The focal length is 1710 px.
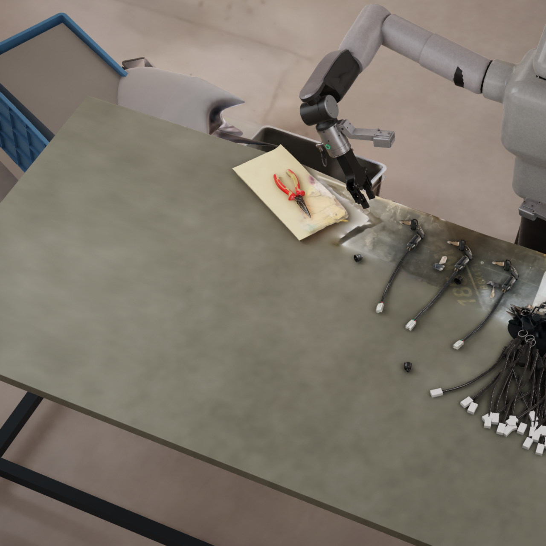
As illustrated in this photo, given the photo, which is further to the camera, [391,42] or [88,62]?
[88,62]

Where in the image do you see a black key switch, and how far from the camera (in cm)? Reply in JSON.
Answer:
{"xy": [511, 280], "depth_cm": 418.3}

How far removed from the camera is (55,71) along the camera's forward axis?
538.9 cm

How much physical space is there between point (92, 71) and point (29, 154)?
12.86 inches

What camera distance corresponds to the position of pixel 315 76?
411.1 centimetres

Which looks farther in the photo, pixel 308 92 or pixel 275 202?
pixel 275 202

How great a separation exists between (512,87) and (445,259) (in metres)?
0.470

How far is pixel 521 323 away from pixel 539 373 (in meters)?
0.160

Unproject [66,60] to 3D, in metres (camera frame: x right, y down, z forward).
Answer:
(-0.652, -0.671, 5.422)

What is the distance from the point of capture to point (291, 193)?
4367 mm

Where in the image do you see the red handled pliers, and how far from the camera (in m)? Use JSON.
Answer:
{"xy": [280, 187], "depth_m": 4.385}

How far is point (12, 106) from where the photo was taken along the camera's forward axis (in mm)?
5258

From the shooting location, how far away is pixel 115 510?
4.622 metres

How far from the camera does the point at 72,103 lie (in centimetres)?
529.0

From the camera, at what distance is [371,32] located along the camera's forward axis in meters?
4.209

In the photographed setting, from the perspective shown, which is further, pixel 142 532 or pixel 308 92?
pixel 142 532

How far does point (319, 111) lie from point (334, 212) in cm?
35.6

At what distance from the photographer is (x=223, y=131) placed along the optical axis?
521.1cm

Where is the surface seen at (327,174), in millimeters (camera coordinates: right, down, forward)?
(169, -307, 5326)
